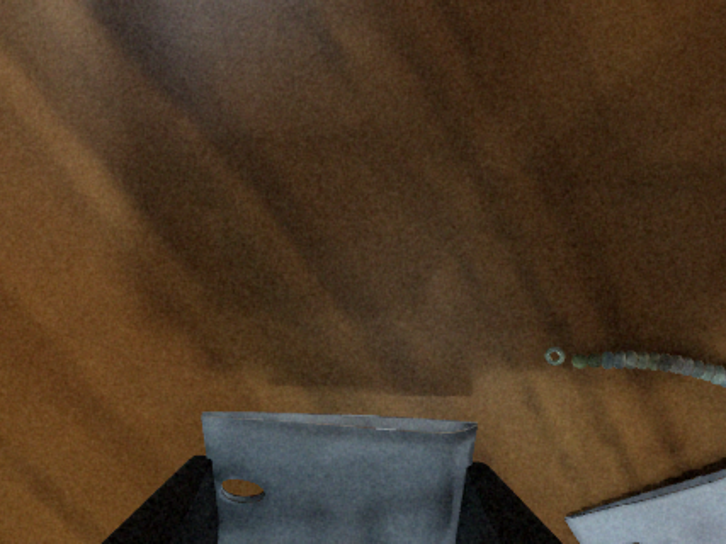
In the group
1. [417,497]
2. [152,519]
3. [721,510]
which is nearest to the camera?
[152,519]

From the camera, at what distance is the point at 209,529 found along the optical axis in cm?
10.8

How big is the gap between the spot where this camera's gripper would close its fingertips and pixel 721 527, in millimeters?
88

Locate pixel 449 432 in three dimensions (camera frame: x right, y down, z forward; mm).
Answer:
(11, 20, 103)

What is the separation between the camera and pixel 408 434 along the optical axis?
0.338 ft

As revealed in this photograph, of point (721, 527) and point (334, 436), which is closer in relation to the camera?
point (334, 436)

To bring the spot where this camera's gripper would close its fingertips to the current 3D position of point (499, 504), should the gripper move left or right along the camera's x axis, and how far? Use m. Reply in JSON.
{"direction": "right", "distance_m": 0.019}

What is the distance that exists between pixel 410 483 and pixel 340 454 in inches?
0.41

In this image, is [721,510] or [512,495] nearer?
[512,495]

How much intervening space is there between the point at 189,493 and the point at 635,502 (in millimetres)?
98

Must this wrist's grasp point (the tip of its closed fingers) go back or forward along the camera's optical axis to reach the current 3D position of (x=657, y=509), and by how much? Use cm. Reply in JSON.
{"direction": "forward", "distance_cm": 4.4}

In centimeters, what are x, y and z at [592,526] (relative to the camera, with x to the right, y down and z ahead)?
(4.6, 5.1, 16.4)

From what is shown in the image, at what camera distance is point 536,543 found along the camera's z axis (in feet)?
0.282

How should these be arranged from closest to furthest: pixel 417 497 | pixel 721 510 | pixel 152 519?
pixel 152 519
pixel 417 497
pixel 721 510

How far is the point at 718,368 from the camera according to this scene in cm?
13.9

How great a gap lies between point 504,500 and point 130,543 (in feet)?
0.141

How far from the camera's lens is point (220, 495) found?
0.369 ft

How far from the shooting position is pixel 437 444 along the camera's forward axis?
0.341 feet

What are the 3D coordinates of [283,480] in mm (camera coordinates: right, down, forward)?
(-11, 28, 110)

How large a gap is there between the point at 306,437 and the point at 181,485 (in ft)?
0.055

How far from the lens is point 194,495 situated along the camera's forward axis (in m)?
0.096

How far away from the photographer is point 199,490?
9.9cm

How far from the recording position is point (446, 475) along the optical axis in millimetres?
107

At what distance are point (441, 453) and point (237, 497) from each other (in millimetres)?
30

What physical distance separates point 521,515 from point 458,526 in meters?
0.024

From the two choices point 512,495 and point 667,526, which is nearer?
point 512,495

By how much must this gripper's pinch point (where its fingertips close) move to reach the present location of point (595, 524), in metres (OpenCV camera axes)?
(0.050, 0.019, 0.049)
